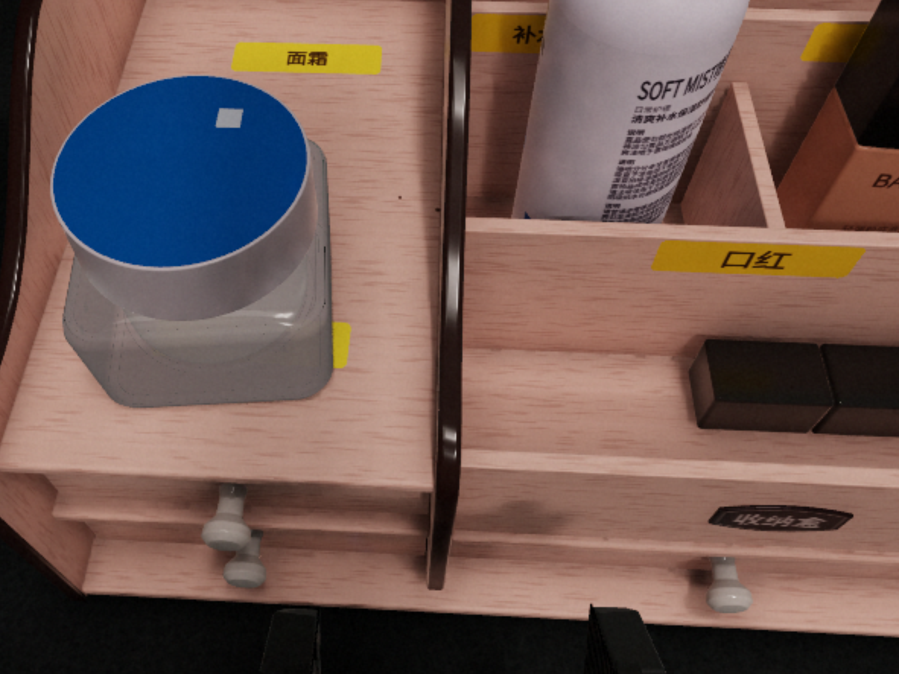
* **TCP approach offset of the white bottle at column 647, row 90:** 5.5 centimetres.
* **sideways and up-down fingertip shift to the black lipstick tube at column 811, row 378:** Right 10.3 centimetres, up 1.9 centimetres.
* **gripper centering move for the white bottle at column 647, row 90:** Right 4.5 centimetres, up 9.9 centimetres.
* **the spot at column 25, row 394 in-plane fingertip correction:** Left 10.2 centimetres, up 2.5 centimetres.
